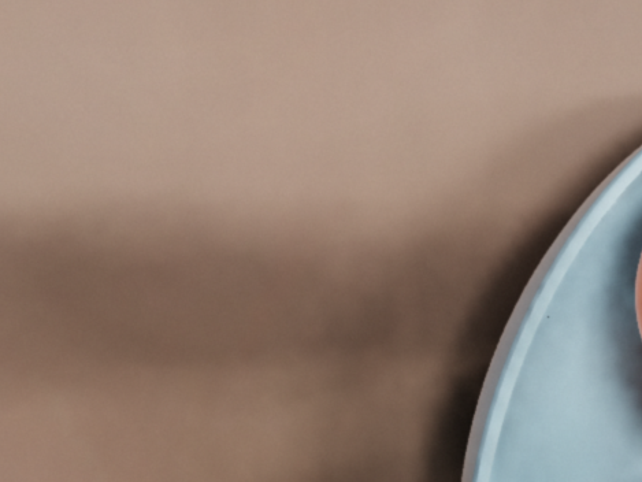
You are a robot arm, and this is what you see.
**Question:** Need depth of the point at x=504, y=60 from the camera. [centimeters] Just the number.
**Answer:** 17.5

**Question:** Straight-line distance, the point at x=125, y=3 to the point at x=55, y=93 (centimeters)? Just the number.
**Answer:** 1.9

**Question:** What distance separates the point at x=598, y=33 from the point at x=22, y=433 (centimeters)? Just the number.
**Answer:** 13.8

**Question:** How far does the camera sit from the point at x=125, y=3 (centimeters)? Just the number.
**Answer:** 15.1

